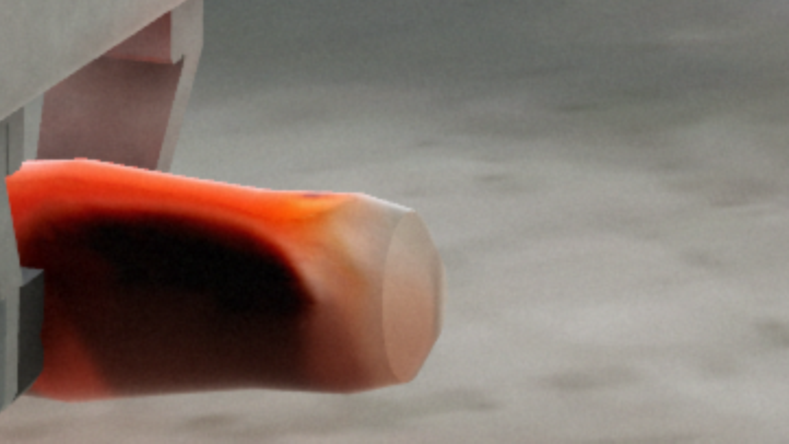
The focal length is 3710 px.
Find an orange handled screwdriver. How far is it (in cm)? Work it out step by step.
Pixel: (357, 300)
Edges: (43, 282), (445, 269)
Size in the image = √((445 - 43)² + (282 - 269)²) = 402 px
True size ≈ 5.3 cm
Depth = focal length · true size / size in the image = 3710 · 5.3 / 402 = 48.9 cm
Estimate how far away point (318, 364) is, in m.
0.49
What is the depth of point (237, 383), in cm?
49.5
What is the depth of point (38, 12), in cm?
45.4
